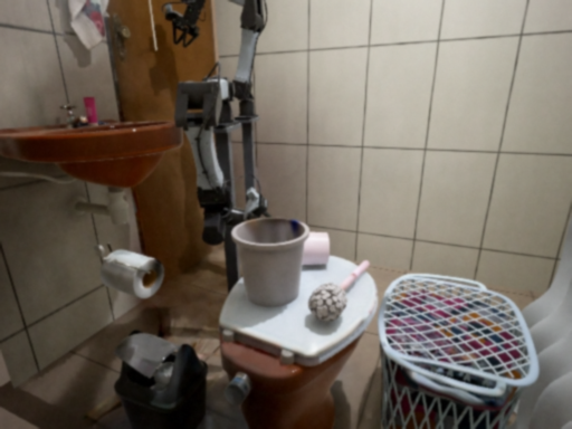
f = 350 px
nearest pick (the toilet seat near 358,333, the white laundry basket near 383,393): The toilet seat.
the small bucket near 264,273 width across: 14.6 centimeters.
the small bucket near 264,273 end-to-end length: 23.2 centimeters.
straight-line distance the terracotta sink basin near 99,146 to the white flowered towel near 85,17: 58.1 centimeters.
